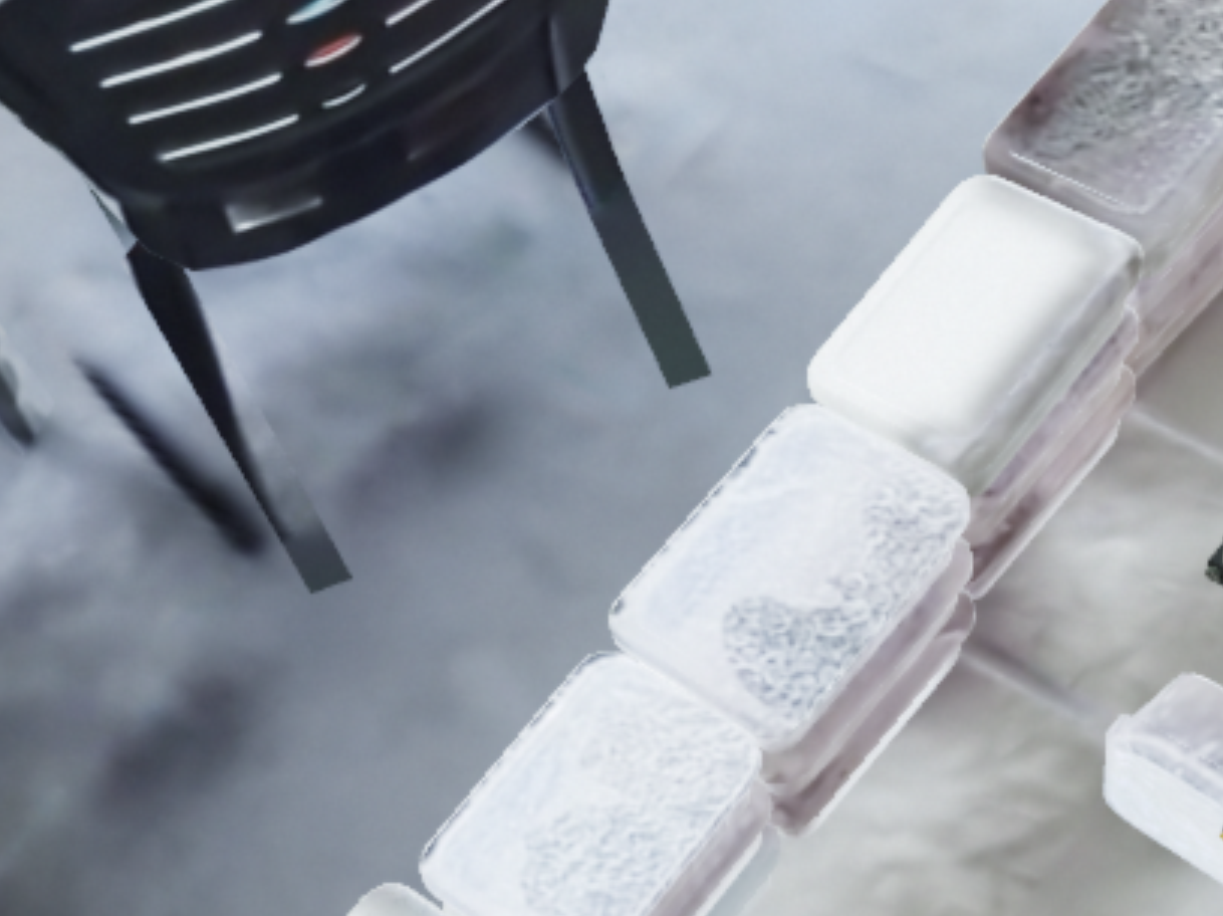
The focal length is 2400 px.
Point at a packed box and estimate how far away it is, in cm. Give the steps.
Location: (766, 598)
Edges: (708, 496), (882, 644)
Size in the image = √((882 − 708)² + (644 − 496)²) = 228 px
Physical size ≈ 9.6 cm
Distance from the camera = focal length × physical size / size in the image = 2400 × 9.6 / 228 = 101.1 cm
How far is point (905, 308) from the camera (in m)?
1.04
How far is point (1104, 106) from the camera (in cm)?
106.8
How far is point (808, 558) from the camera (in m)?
1.00
